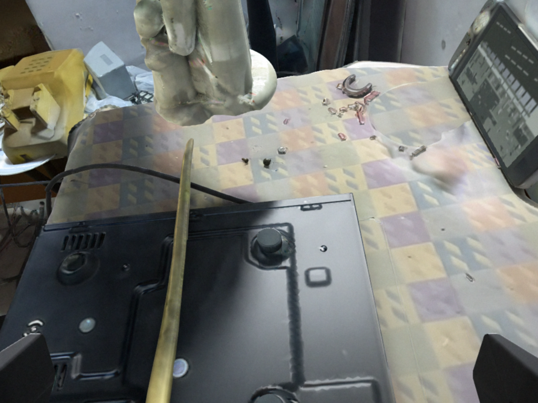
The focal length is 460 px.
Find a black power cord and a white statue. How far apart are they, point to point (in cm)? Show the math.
Black power cord: pixel (55, 180), depth ≈ 37.9 cm
White statue: pixel (193, 89), depth ≈ 28.0 cm
Difference in the image plane ≈ 13.8 cm
Depth difference = 37.9 - 28.0 = 9.9 cm
Distance = √(difference in the image plane² + depth difference²) = √(13.8² + 9.9²) = 17.0 cm
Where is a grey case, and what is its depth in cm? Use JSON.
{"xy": [116, 72], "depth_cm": 86.8}
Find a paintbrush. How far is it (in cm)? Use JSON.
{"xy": [161, 381], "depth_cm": 22.5}
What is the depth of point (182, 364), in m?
0.23
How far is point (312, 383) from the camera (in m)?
0.23
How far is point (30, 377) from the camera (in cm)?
9.7
